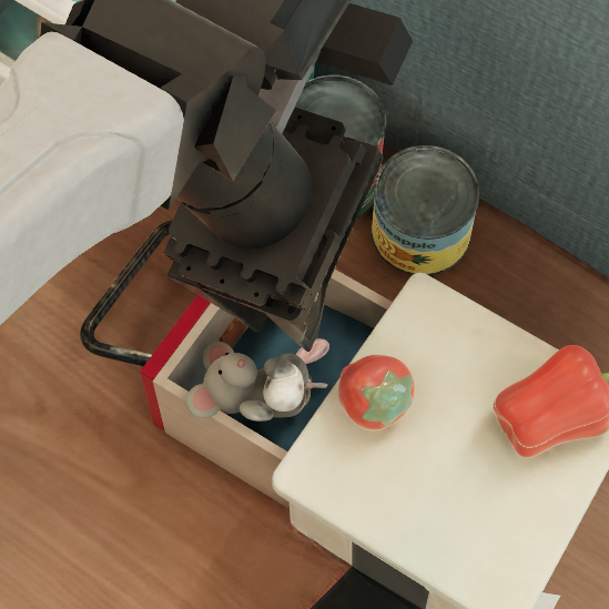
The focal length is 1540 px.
Please compute the straight-line distance between the red bell pepper at (561, 381) and the red strawberry at (387, 385). In inches, please. No need to be exact. Leave out the unit.
=> 4
